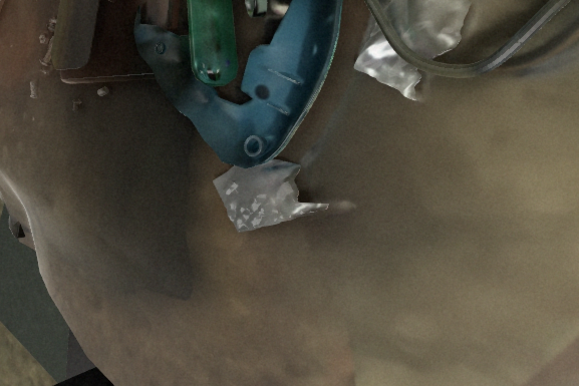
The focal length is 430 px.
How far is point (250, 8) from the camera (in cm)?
26.0
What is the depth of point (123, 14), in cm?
31.4
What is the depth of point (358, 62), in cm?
22.6
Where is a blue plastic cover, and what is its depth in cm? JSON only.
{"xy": [304, 48], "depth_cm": 24.1}
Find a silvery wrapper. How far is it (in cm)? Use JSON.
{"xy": [278, 203], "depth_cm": 24.5}
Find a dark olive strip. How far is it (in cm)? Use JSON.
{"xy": [71, 34], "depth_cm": 32.2}
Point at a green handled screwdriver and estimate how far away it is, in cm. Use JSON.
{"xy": [209, 63], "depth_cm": 24.7}
